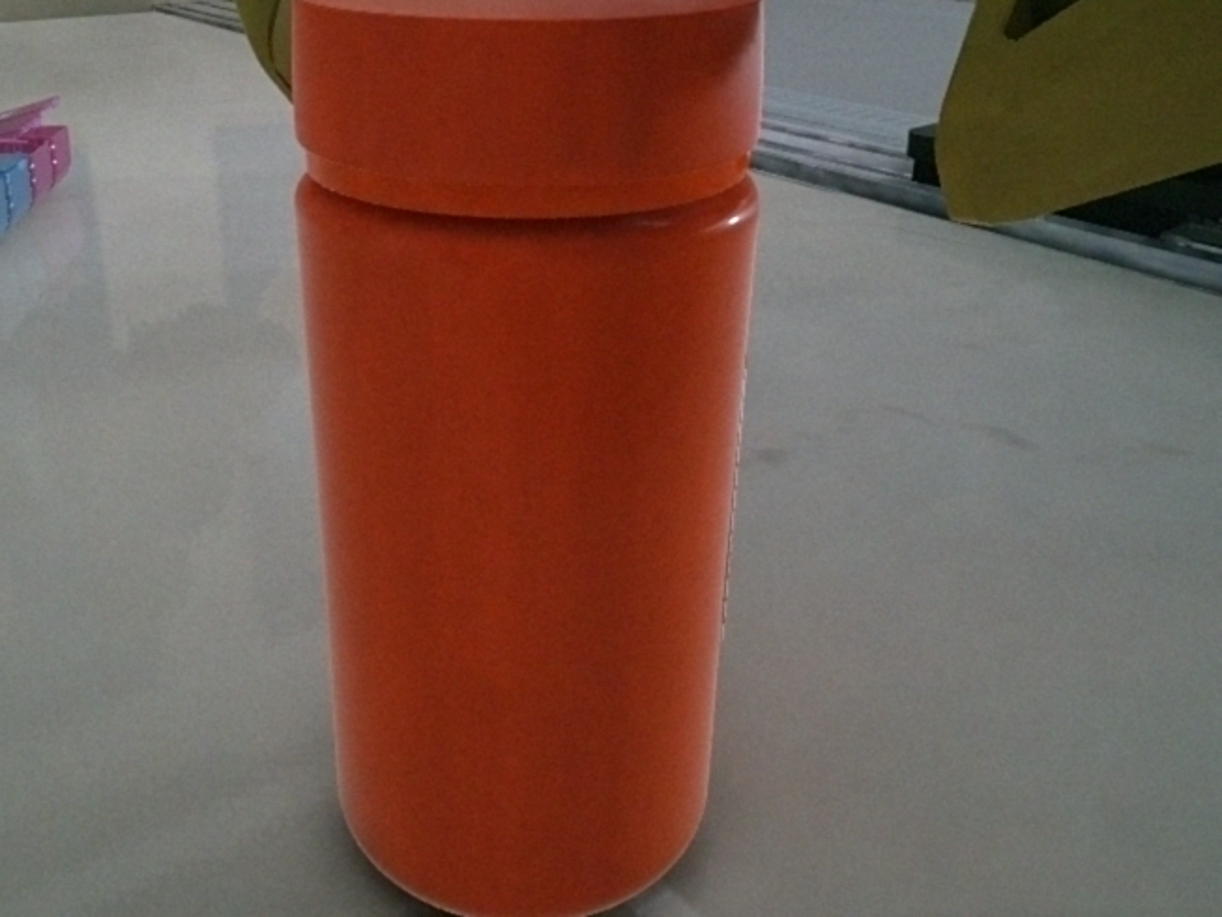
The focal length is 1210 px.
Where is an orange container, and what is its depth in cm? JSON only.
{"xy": [541, 137], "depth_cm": 11.2}
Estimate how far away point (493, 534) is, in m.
0.129
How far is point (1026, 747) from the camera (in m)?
0.188
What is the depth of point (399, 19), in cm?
11.2
